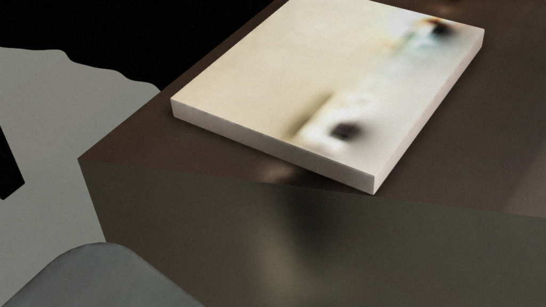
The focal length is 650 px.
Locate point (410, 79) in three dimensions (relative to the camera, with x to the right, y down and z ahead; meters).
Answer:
(0.066, -0.036, 0.311)

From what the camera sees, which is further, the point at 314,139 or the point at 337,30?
the point at 337,30

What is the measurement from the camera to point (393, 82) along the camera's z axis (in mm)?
310

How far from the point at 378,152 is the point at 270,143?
0.048 m

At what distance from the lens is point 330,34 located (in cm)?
34.5

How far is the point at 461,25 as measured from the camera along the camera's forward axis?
34.4 cm

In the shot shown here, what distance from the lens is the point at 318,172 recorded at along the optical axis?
0.281 m

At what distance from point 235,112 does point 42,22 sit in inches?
28.79

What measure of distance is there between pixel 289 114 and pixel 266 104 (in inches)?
0.54

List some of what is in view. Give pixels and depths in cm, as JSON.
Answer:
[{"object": "flat white box", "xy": [283, 89], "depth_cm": 31.1}]

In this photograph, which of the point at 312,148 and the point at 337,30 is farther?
the point at 337,30

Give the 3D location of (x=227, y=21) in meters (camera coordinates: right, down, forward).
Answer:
(-0.051, -0.147, 0.718)

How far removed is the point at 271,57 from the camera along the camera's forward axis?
332mm

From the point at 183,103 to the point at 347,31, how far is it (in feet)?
0.329

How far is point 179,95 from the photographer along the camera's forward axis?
1.023 ft

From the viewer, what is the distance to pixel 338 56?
32.9 centimetres

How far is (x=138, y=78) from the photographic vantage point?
887mm

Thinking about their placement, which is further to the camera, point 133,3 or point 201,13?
point 133,3
